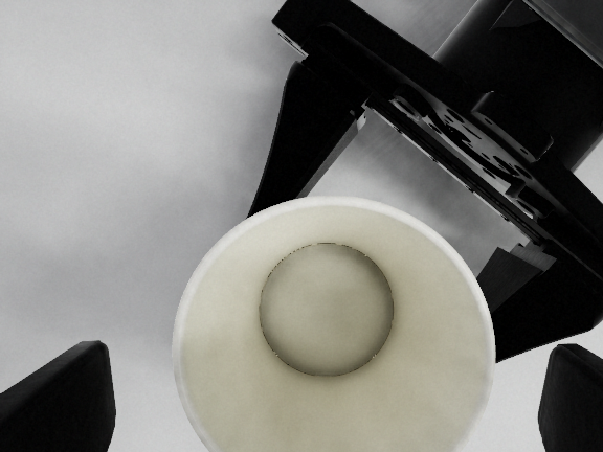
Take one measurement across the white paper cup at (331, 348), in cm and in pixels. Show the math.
Real span ≈ 7.8 cm
Endpoints: (171, 348), (495, 348)
Span in pixels = 495 − 171 = 324 px
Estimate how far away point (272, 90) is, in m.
0.216
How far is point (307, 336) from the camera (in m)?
0.207
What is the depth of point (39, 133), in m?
0.213
